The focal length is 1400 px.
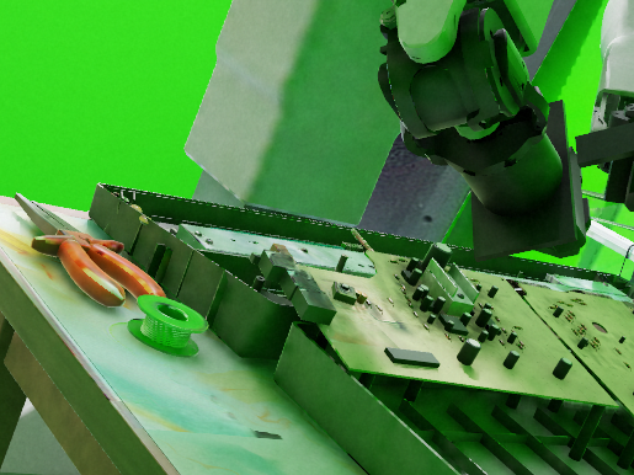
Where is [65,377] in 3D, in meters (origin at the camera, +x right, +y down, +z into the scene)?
(-0.154, 0.086, 0.862)

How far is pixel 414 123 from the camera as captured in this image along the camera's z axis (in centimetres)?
78.4

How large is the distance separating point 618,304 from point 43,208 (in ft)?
1.642

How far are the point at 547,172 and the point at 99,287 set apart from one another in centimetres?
31.1

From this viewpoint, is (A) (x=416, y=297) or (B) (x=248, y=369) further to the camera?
(A) (x=416, y=297)

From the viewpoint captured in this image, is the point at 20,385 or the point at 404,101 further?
the point at 20,385

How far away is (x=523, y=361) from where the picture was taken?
1008 millimetres

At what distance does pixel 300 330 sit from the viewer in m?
0.925

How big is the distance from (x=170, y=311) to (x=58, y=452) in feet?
2.792

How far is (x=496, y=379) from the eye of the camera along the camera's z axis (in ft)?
3.148

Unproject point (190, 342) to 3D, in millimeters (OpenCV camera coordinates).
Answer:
(-86, 71, 947)

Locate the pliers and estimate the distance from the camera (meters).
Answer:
(111, 268), 1.001 meters

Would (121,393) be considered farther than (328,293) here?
No

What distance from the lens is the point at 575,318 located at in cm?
113.1

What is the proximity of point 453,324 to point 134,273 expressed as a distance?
228mm

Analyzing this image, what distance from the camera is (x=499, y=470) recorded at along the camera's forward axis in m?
0.944

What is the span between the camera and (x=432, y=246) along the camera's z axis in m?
1.055

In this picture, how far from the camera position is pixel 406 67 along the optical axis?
773 millimetres
